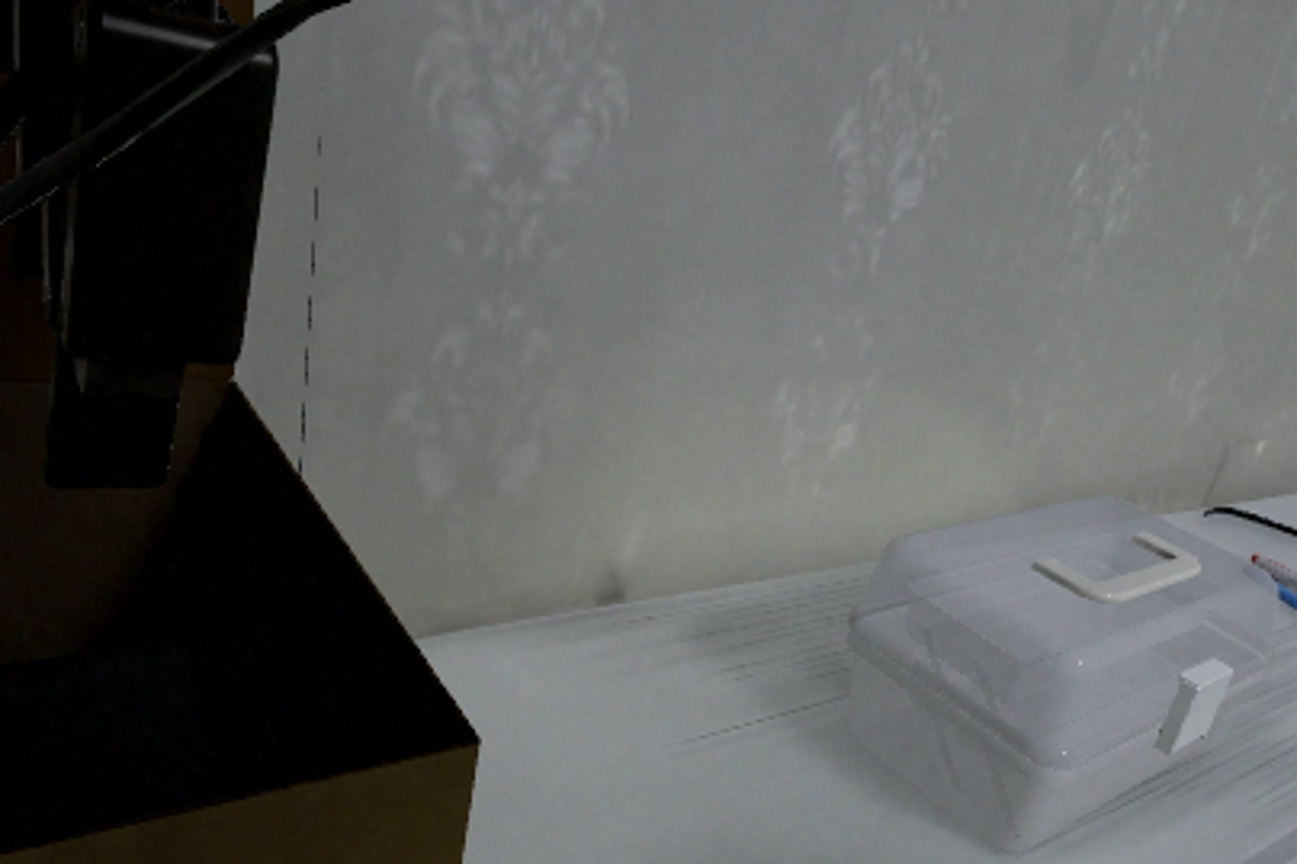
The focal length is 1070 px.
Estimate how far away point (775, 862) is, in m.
0.514
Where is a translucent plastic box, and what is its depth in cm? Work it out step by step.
Pixel: (1109, 615)
Edges: (911, 533), (1184, 755)
Apparent span = sqrt((1184 - 911)^2 + (755 - 533)^2) = 352 px
True span: about 19.2 cm
Depth = focal length * true span / apparent span = 1070 * 19.2 / 352 = 58.4 cm
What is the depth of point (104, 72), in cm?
16.1
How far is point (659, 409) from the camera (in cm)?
66.7
